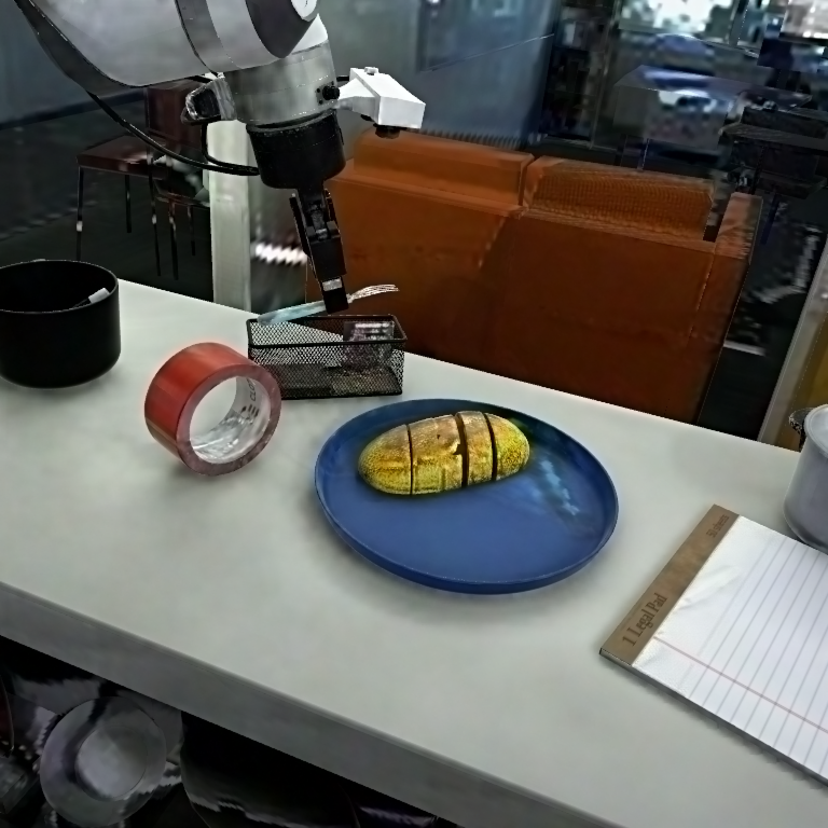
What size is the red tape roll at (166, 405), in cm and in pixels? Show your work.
Actual size ≈ 10.9 cm
Edges: (161, 366), (264, 448)
Apparent size = √((264 - 161)² + (448 - 366)²) = 132 px
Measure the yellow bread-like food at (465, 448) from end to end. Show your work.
Actual size ≈ 15.2 cm
Edges: (359, 470), (525, 436)
Apparent size = √((525 - 359)² + (470 - 436)²) = 169 px
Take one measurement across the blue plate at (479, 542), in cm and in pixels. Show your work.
Actual size ≈ 24.7 cm
Edges: (315, 469), (615, 524)
Apparent size = √((615 - 315)² + (524 - 469)²) = 305 px
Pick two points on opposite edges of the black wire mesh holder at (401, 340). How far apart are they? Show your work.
Actual size ≈ 8.5 cm
Edges: (326, 315), (329, 398)
Apparent size = √((329 - 326)² + (398 - 315)²) = 83 px
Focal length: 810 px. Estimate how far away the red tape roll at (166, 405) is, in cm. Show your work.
Depth = focal length × actual size / apparent size = 810 × 10.9 / 132 = 66.9 cm
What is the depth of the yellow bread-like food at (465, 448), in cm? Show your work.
Depth = focal length × actual size / apparent size = 810 × 15.2 / 169 = 72.9 cm
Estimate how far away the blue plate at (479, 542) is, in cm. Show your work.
Depth = focal length × actual size / apparent size = 810 × 24.7 / 305 = 65.6 cm
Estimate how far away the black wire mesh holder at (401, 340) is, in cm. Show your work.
Depth = focal length × actual size / apparent size = 810 × 8.5 / 83 = 83.0 cm
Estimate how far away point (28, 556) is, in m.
0.570
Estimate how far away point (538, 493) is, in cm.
68.2
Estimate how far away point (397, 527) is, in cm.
62.7
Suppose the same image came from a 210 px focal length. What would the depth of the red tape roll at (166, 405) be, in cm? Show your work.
Depth = focal length × actual size / apparent size = 210 × 10.9 / 132 = 17.3 cm
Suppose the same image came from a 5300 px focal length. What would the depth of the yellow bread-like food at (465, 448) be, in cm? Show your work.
Depth = focal length × actual size / apparent size = 5300 × 15.2 / 169 = 476.7 cm
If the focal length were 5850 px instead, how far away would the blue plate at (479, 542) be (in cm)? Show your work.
Depth = focal length × actual size / apparent size = 5850 × 24.7 / 305 = 473.8 cm
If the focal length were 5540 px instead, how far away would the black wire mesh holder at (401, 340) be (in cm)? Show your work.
Depth = focal length × actual size / apparent size = 5540 × 8.5 / 83 = 567.3 cm
